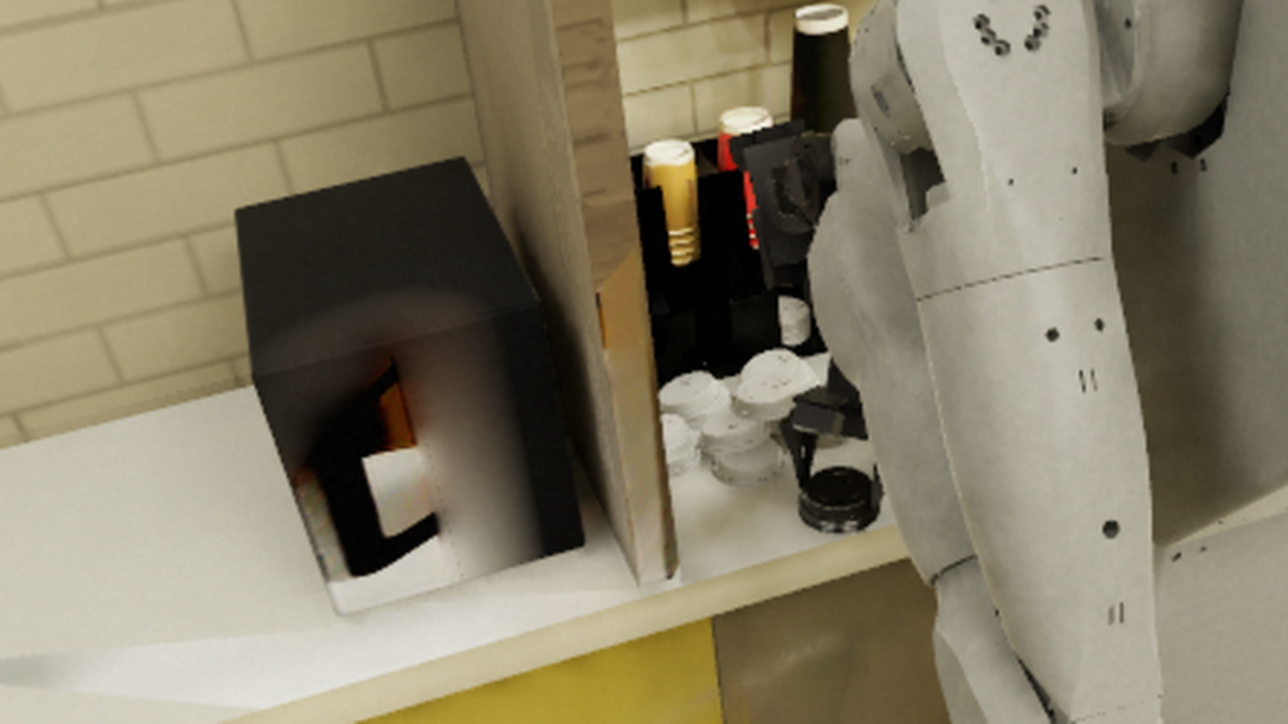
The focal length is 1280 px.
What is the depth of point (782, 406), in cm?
140.8
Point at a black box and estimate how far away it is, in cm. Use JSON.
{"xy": [403, 377], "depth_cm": 113.5}
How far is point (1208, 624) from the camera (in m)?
1.005
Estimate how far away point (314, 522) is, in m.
1.192
